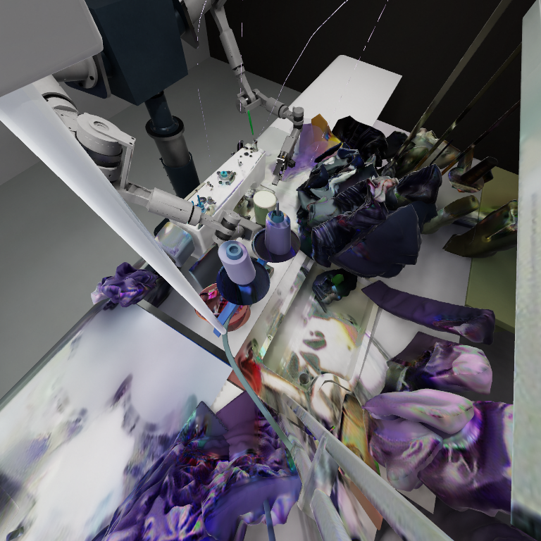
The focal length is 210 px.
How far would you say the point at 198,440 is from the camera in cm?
61.5

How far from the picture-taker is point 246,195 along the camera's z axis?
106.8 cm

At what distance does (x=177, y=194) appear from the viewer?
3.999 feet

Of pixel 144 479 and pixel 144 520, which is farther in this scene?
pixel 144 479

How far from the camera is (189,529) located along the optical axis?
0.422m

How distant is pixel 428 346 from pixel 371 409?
30.5 cm

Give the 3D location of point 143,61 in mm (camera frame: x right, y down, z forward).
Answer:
(-409, -672, 669)

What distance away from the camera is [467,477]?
50.1 centimetres

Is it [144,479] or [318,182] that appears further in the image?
[318,182]

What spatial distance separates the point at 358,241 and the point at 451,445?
0.608 m

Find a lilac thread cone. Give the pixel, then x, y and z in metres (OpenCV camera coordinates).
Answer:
[273,244], at (0.008, -0.069, 0.542)

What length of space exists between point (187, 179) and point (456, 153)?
1.303m

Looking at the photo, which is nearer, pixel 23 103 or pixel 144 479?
pixel 23 103

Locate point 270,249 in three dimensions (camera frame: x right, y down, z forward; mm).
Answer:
(1, -57, 567)

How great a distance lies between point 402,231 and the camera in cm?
63.4

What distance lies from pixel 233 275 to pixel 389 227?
1.599ft

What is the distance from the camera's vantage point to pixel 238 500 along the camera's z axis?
0.438 m

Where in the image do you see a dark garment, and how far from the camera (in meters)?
(404, 213), 0.629 meters

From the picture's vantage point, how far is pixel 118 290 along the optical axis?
0.651 metres
